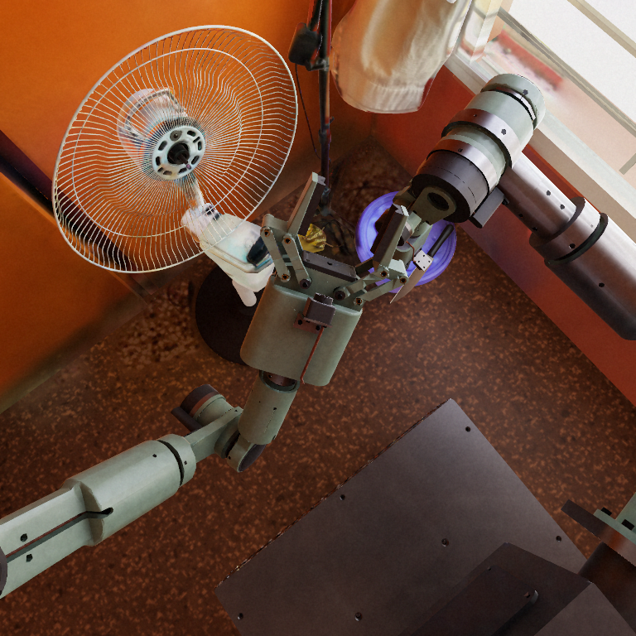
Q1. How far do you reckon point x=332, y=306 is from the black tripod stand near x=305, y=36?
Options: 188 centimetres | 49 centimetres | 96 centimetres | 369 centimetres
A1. 49 centimetres

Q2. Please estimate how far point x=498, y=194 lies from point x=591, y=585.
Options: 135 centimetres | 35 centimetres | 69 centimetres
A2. 35 centimetres

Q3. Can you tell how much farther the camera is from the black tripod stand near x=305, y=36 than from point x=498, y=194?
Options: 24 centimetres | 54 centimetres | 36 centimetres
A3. 24 centimetres

